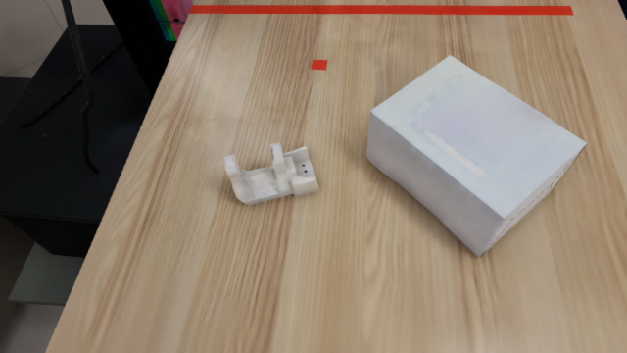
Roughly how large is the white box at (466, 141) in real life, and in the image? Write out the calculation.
Physical span ~ 16.0 cm
Opposite edges: (404, 86), (536, 203)
Apparent span = sqrt((536 - 404)**2 + (203 - 86)**2) = 176 px
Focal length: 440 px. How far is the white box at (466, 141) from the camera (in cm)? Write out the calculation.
Distance from the camera = focal length * physical span / apparent span = 440 * 16.0 / 176 = 40.0 cm
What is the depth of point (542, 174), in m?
0.37
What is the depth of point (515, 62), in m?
0.55
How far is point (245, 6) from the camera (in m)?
0.66
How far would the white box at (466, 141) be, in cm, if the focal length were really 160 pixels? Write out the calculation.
Distance from the camera = focal length * physical span / apparent span = 160 * 16.0 / 176 = 14.5 cm
